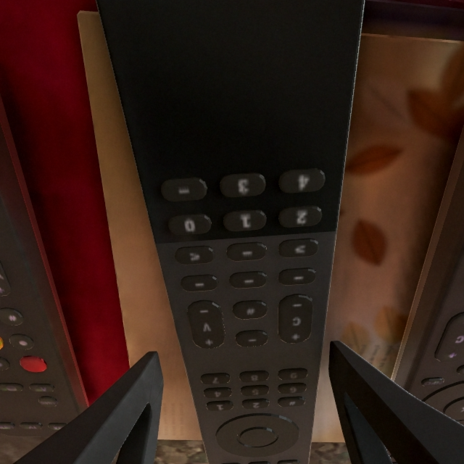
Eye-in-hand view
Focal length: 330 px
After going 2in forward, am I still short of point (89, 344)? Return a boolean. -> false
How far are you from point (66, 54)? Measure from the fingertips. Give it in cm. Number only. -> 9.9
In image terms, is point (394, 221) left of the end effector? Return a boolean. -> false
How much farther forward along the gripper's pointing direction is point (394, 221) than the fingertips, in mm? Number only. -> 5
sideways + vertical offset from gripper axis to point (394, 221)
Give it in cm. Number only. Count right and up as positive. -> (4.2, 4.6)
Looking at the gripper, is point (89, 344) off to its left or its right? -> left
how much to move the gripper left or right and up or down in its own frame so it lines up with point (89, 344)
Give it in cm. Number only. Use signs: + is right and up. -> (-6.2, -1.4)
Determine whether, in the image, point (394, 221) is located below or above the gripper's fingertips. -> above
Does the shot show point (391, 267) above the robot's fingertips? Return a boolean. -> true
